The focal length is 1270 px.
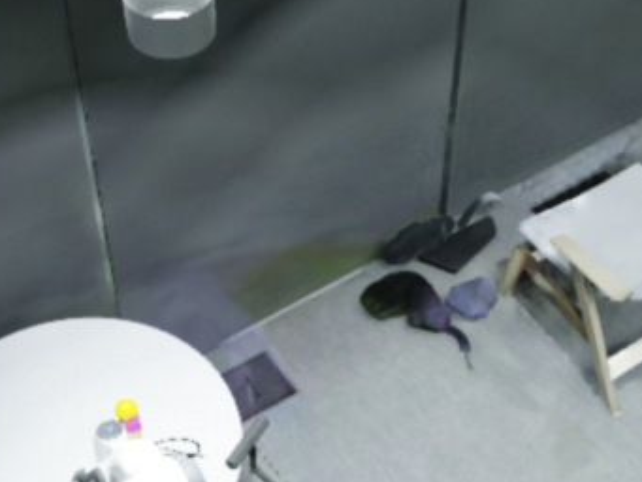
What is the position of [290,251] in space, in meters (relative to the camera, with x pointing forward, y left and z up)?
(4.816, 0.114, -0.039)

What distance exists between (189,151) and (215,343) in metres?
1.027

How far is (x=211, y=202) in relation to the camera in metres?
4.362

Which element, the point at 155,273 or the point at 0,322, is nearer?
the point at 0,322

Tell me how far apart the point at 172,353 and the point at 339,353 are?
106.7cm

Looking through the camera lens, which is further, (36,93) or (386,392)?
(386,392)

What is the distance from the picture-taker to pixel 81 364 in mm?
3948

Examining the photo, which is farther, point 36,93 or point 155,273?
point 155,273

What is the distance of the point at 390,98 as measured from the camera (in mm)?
4598

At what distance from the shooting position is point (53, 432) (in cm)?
377.4

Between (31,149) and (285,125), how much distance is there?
37.79 inches

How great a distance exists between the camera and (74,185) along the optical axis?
3.931 meters

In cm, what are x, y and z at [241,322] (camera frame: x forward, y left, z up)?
(491.7, 30.7, -31.7)

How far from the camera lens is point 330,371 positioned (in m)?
4.837

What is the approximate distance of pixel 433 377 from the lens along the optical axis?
482.4cm

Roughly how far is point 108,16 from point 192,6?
4.933 ft

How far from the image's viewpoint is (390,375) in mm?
4828
